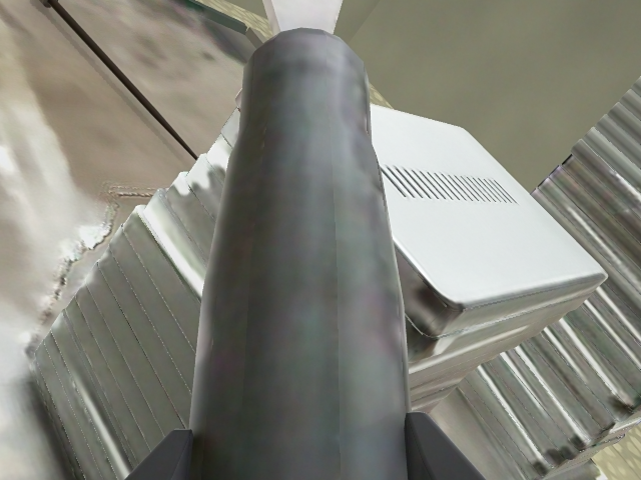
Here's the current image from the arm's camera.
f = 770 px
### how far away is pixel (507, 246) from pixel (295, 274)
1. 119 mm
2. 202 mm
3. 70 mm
2

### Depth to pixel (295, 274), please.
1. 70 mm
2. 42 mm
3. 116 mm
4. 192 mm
3

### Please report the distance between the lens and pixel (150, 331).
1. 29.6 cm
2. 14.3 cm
1

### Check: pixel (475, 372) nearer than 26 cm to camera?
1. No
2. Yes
1

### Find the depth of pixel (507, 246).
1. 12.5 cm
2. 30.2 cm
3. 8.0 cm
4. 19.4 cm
2

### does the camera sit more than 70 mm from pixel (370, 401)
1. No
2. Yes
2

